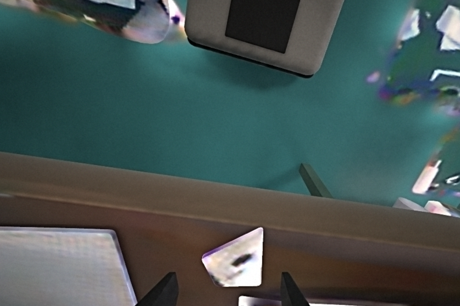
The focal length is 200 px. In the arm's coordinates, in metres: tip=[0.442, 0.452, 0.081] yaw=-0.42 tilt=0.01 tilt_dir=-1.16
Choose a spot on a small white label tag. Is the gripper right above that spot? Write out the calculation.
Small white label tag: at (222, 267)
Where the gripper would land: (231, 256)
Gap right in the image ≈ -0.006 m
Gap up in the image ≈ -0.009 m
Image right, in the arm's axes = (cos(yaw), sin(yaw)) = (cos(-0.42), sin(-0.42)) = (0.913, -0.408)
Image up, in the arm's axes = (-sin(yaw), cos(yaw)) = (0.408, 0.913)
Move = gap right × image right + gap up × image up = -0.006 × (0.913, -0.408) + (-0.009) × (0.408, 0.913) = (-0.009, -0.006) m
New position = tip + move = (0.442, 0.452) + (-0.009, -0.006) = (0.433, 0.446) m
Distance to move = √((-0.009)² + (-0.006)²) = 0.011 m
Lined up (within 0.02 m)? 0.011 < 0.02, so yes
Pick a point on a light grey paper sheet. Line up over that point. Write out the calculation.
Light grey paper sheet: at (44, 265)
Where the gripper would land: (231, 256)
Gap right in the image ≈ -0.106 m
Gap up in the image ≈ -0.007 m
Image right, in the arm's axes = (cos(yaw), sin(yaw)) = (cos(-0.42), sin(-0.42)) = (0.913, -0.408)
Image up, in the arm's axes = (-sin(yaw), cos(yaw)) = (0.408, 0.913)
Move = gap right × image right + gap up × image up = -0.106 × (0.913, -0.408) + (-0.007) × (0.408, 0.913) = (-0.100, 0.037) m
New position = tip + move = (0.442, 0.452) + (-0.100, 0.037) = (0.342, 0.489) m
Distance to move = √((-0.100)² + 0.037²) = 0.107 m
Lined up before the move (within 0.02 m)? 0.107 ≥ 0.02, so no
